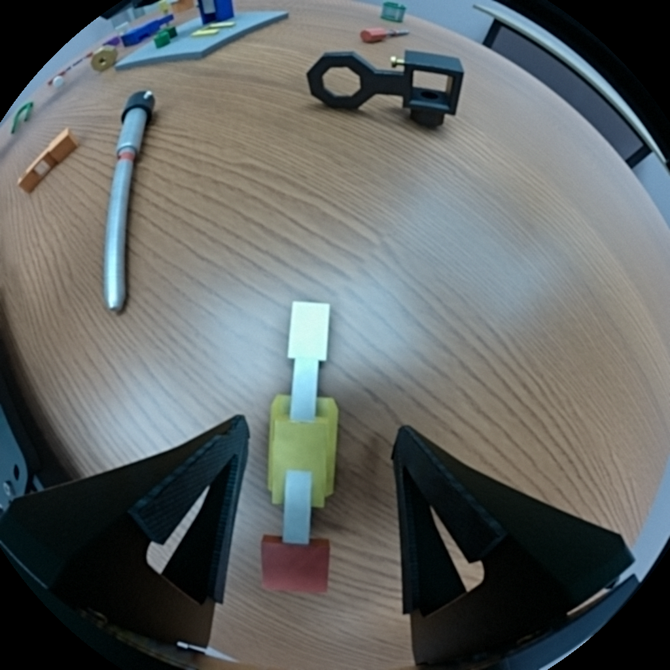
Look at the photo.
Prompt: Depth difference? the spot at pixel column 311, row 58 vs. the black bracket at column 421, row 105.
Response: Looks like 3.8cm.

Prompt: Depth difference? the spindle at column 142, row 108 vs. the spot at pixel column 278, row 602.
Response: Looks like 3.0cm.

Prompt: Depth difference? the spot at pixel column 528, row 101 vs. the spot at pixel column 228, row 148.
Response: Looks like 5.8cm.

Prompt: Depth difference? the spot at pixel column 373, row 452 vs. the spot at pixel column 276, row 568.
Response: Looks like 4.3cm.

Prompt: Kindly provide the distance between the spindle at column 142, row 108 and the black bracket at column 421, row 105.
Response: It comes to 21.2cm.

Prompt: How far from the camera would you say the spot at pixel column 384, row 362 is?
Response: Its depth is about 12.1cm.

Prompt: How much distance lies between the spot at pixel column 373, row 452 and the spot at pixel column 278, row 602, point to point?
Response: Estimated: 10.3cm.

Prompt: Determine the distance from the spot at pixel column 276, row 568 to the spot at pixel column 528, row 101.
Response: The distance is about 49.3cm.

